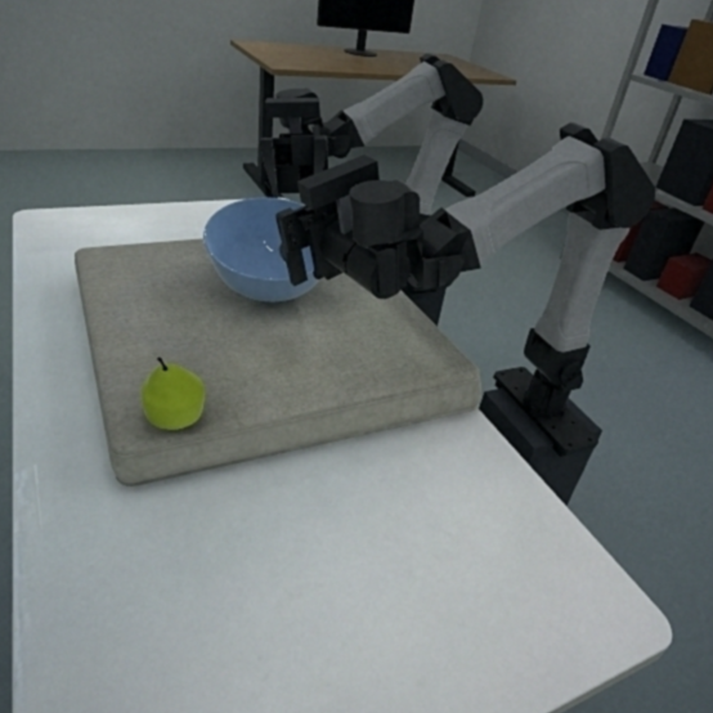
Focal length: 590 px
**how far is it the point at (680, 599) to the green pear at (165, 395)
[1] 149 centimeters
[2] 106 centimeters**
1

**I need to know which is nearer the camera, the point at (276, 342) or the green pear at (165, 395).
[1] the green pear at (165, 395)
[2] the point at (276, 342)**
1

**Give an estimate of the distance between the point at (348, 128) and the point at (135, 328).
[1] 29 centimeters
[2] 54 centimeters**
2

